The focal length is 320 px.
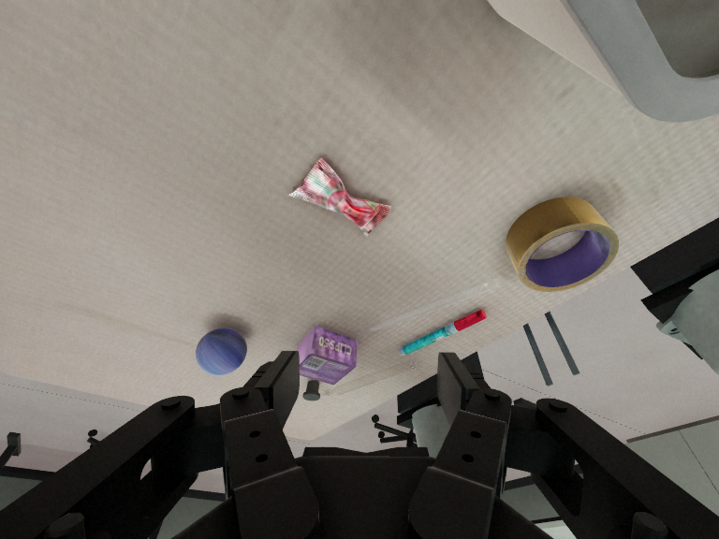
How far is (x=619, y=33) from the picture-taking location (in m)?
0.080

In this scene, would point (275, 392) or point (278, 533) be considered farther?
point (275, 392)

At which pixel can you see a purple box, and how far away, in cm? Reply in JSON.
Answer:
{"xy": [315, 354], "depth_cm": 43.2}

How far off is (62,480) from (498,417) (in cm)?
10.3

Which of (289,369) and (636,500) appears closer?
(636,500)

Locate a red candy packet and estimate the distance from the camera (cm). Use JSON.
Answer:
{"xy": [328, 187], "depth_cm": 29.7}

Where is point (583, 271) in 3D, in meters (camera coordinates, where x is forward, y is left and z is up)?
(0.317, -0.236, -0.002)

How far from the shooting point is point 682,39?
0.112 metres

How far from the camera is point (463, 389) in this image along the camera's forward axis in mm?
108

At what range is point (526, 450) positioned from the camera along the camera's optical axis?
0.093 m

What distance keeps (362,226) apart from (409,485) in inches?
10.69

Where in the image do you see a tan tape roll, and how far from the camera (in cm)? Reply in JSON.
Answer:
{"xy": [583, 214], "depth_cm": 27.5}

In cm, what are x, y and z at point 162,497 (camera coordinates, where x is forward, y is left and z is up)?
(9.0, 5.2, -6.1)

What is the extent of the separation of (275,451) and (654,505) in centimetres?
7.7

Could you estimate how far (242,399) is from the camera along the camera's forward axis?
10.2 centimetres

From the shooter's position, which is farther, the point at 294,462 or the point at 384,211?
the point at 384,211

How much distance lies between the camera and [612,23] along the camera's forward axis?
0.079 metres

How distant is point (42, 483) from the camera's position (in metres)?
0.070

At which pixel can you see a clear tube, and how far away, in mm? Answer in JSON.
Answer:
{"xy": [368, 379], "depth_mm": 547}

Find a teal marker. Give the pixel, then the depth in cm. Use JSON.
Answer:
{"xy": [435, 335], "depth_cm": 45.1}

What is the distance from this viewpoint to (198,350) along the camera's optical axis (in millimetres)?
435

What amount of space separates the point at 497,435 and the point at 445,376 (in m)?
0.059
